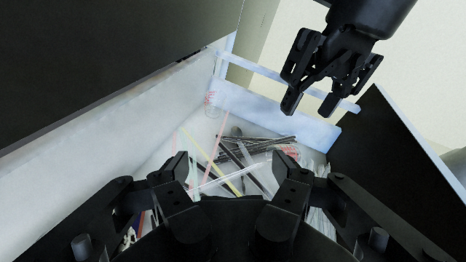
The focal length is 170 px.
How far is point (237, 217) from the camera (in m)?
0.071
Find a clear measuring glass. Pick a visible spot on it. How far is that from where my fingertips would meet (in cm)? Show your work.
Where the fingertips would meet: at (230, 159), depth ≈ 15.2 cm
Clear measuring glass: at (214, 105), depth ≈ 34.3 cm
Forward = object depth − fingertip depth = 34.3 − 15.2 = 19.1 cm
Right of the fingertips ≈ -3.5 cm
Down from the fingertips ≈ -7.6 cm
Total distance = √(forward² + right² + down²) = √(19.1² + (-3.5)² + (-7.6)²) = 20.9 cm
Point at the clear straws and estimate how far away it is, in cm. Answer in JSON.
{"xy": [203, 189], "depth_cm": 21.4}
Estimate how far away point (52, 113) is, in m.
0.095
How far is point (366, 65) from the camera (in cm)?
23.6
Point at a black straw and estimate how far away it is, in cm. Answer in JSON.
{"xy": [250, 149], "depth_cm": 31.6}
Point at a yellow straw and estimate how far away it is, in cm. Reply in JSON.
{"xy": [198, 146], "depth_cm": 28.6}
